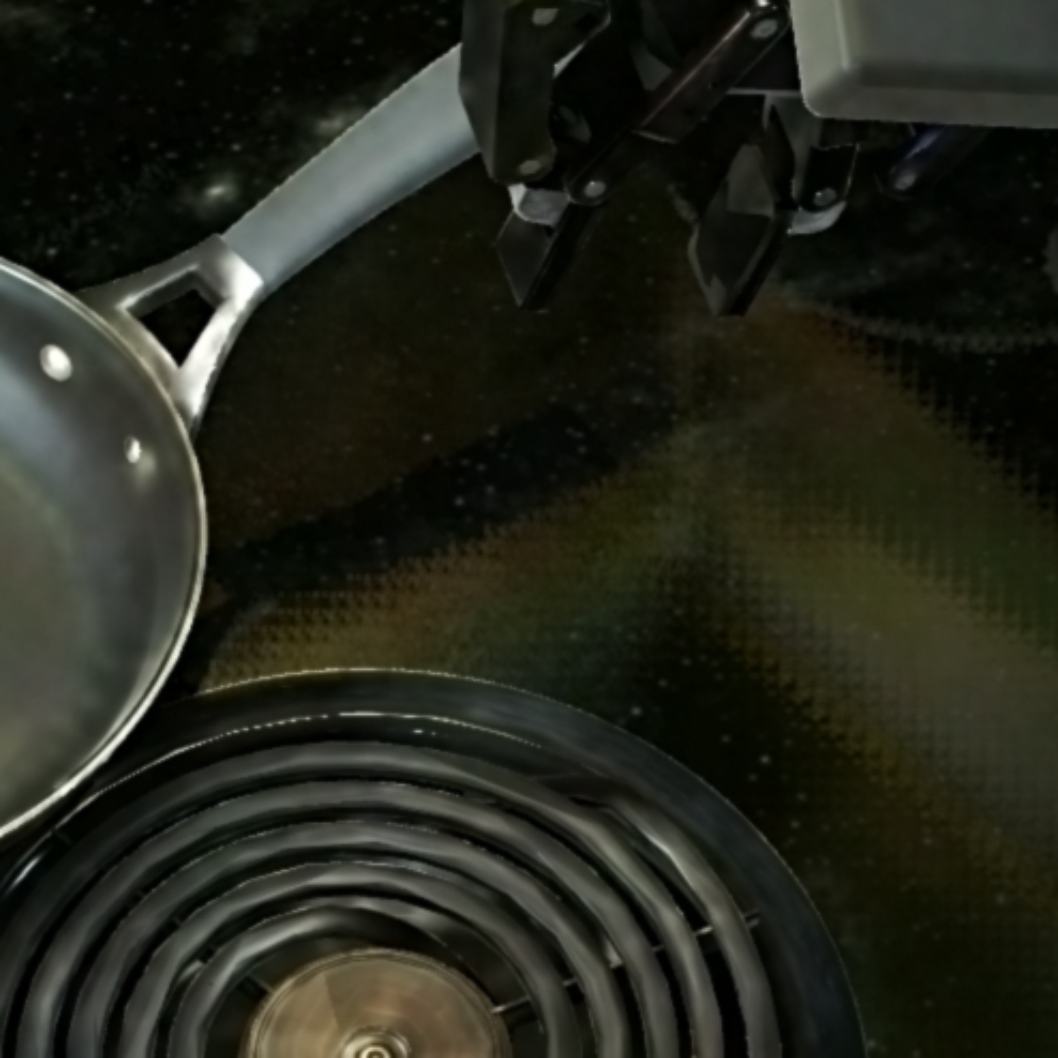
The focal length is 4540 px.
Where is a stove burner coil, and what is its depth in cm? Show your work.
Position in the image: (328, 994)
Endpoints: (25, 899), (731, 899)
Size in pixels = 731 - 25 = 706 px
Real size: about 16.9 cm
Distance = focal length * real size / size in pixels = 4540 * 16.9 / 706 = 108.7 cm
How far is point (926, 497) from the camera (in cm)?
119.0
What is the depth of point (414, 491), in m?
1.192
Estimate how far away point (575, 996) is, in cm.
108.3
